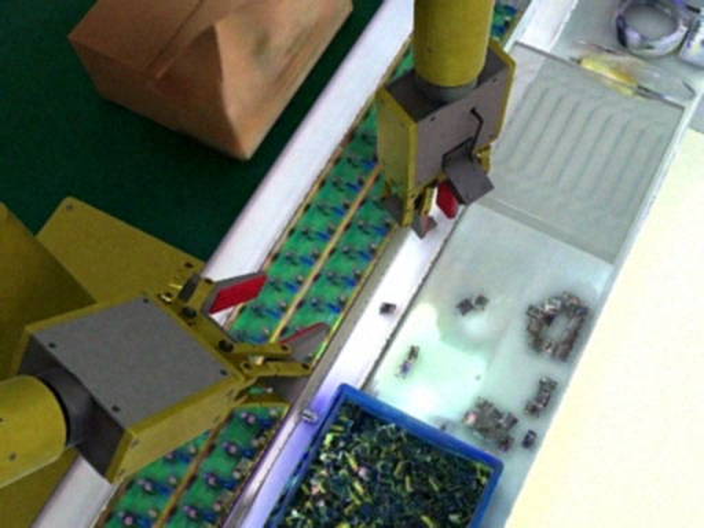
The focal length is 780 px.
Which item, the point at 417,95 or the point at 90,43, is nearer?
the point at 417,95

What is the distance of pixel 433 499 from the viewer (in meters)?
0.635

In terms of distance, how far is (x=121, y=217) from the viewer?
1.629 metres

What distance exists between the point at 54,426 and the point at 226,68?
1233mm

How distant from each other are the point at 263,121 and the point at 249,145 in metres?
0.059

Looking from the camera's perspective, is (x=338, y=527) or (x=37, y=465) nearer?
(x=37, y=465)

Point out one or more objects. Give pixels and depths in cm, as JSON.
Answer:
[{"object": "blue tray", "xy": [458, 447], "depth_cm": 62.7}]

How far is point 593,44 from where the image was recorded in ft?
2.699

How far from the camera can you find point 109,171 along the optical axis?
167.7cm

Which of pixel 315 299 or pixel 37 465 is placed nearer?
pixel 37 465

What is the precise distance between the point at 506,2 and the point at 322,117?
27.1cm

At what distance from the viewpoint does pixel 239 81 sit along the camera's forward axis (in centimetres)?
151.1

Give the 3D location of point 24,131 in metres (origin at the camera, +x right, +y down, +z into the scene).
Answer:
(-0.725, -0.293, 1.729)

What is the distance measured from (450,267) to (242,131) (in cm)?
94.0

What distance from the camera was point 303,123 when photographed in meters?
0.818

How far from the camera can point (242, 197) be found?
64.39 inches

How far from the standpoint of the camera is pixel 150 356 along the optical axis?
1.489 feet

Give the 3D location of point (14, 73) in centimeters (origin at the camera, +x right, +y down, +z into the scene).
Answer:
(-77.5, -43.7, 179.5)
